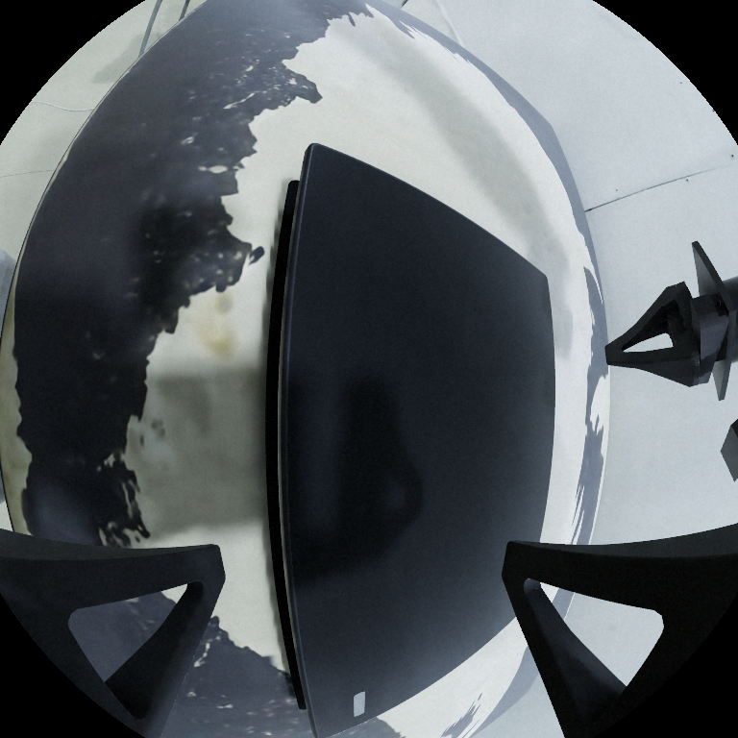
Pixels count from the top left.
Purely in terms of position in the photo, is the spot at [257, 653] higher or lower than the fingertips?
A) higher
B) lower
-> B
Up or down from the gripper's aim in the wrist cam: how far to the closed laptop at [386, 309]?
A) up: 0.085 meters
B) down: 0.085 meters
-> A
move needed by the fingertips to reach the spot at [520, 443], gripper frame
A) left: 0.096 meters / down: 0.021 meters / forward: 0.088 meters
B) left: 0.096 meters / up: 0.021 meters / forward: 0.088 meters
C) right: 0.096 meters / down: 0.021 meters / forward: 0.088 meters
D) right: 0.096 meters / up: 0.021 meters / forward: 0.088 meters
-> D
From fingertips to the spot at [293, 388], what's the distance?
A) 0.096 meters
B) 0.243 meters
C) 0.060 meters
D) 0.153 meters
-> C
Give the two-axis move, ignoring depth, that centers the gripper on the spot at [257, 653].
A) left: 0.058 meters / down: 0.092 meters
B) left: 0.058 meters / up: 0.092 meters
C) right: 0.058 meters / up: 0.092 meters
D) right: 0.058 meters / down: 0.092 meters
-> A
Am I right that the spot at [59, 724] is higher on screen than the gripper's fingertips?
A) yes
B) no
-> B
